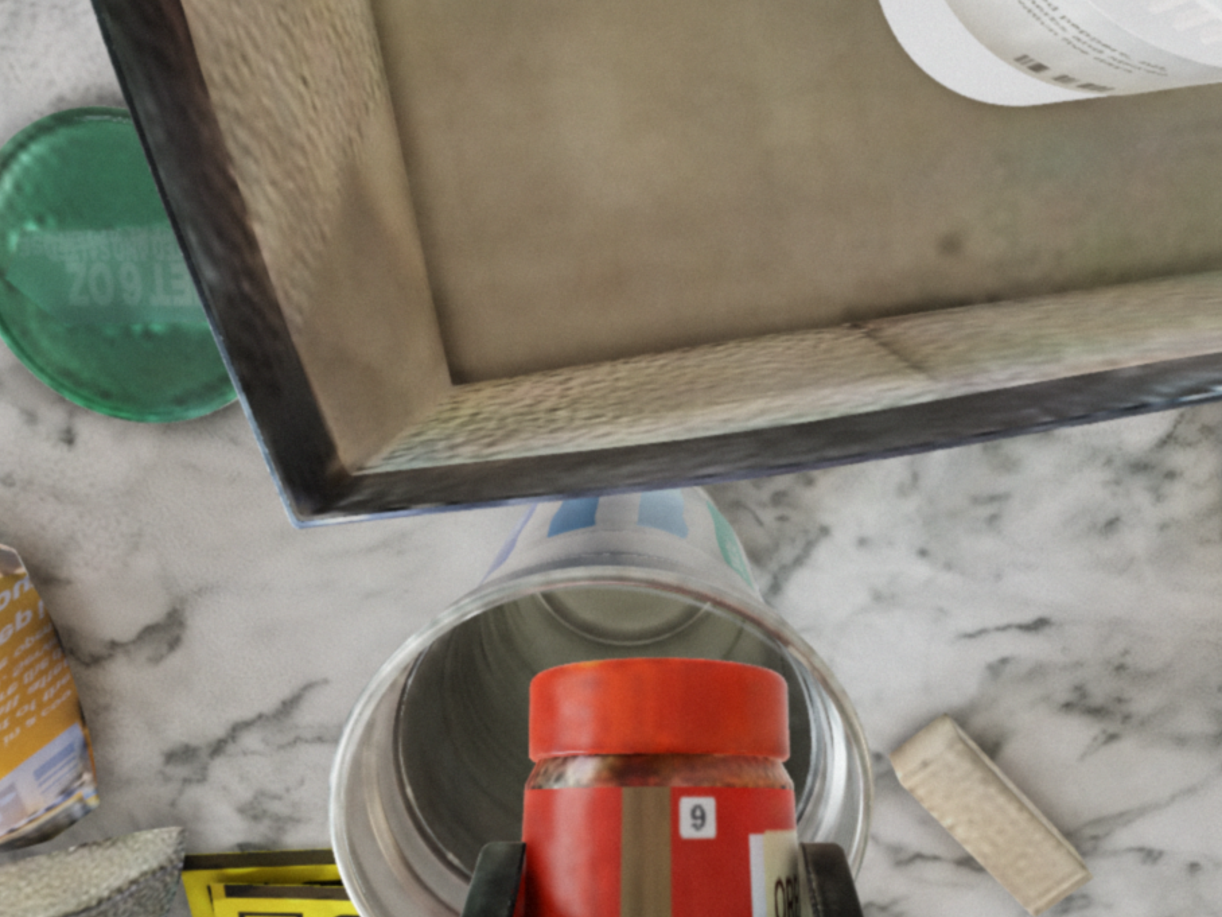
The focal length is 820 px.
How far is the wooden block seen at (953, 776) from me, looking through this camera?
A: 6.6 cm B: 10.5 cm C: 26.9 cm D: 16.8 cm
C
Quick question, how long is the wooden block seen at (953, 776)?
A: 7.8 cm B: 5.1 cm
A
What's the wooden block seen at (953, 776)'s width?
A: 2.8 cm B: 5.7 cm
A
